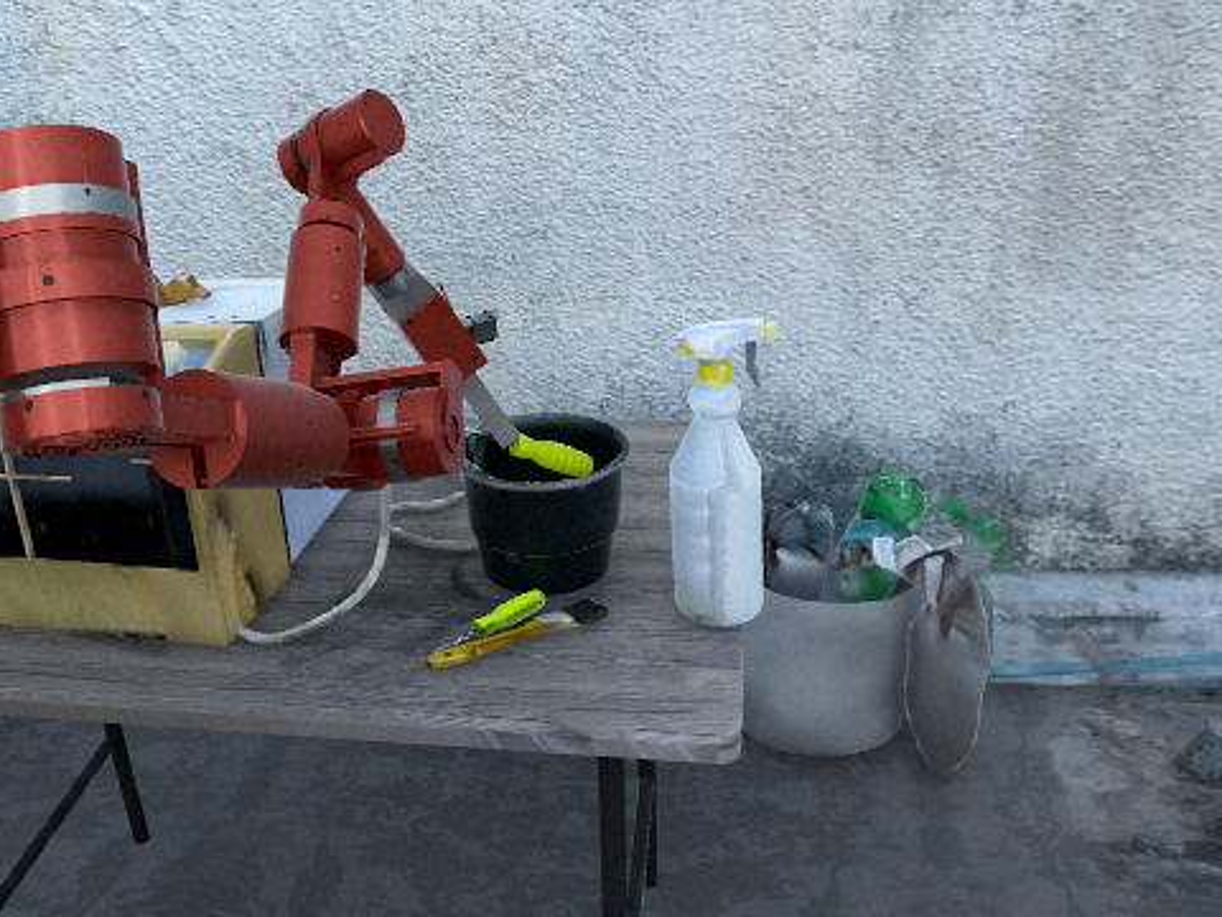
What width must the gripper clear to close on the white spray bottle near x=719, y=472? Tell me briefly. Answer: My estimate is 0.08 m.
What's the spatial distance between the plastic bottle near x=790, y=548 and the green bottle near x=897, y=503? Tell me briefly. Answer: Looks like 0.17 m.
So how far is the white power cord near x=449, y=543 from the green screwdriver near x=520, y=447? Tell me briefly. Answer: I get 0.18 m.
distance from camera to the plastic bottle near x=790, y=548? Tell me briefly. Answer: Roughly 1.89 m.
